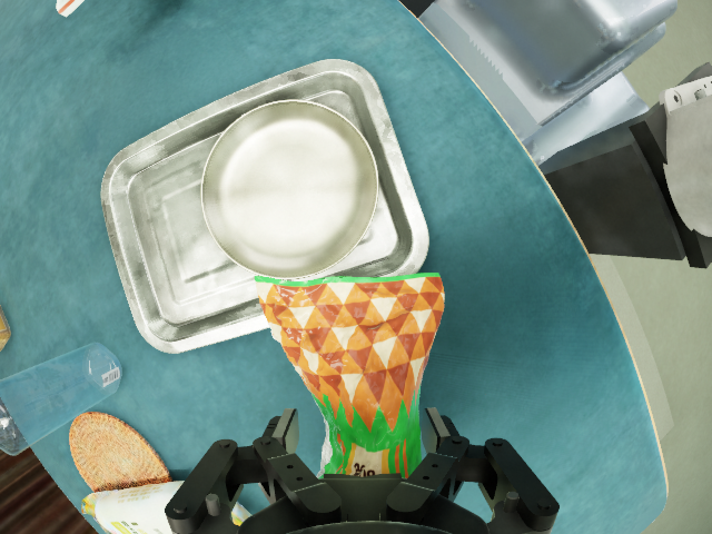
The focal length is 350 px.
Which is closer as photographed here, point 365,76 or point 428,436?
point 428,436

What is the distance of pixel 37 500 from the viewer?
315mm

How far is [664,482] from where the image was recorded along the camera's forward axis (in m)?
0.282

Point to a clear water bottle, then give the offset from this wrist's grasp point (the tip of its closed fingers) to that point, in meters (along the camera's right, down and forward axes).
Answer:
(71, 381), offset (-0.235, 0.003, 0.022)

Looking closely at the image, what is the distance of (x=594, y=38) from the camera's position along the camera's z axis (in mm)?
254

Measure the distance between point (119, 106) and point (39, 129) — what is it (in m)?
0.134

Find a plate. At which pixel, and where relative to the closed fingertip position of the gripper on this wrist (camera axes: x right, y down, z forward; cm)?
(322,176), offset (-2.8, -15.9, 7.2)

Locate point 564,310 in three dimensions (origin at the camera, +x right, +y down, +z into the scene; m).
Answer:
(0.182, 0.038, 0.269)

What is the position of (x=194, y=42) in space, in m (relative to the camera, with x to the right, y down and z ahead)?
(-0.151, -0.209, 0.258)

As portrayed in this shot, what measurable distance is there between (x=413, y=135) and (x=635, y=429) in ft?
1.288

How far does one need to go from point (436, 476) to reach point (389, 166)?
20.0cm

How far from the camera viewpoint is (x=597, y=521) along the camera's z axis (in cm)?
28.6

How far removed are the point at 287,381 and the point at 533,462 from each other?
25.2 centimetres

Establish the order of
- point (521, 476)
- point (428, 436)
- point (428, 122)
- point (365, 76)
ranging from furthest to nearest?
point (428, 122) > point (365, 76) > point (428, 436) > point (521, 476)

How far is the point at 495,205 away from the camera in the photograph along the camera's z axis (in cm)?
26.4

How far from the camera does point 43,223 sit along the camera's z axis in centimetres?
27.3

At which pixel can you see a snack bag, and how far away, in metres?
(364,324), 0.160 metres

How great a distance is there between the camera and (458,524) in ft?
0.294

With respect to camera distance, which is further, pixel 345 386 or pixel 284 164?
pixel 284 164

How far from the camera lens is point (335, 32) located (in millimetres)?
256
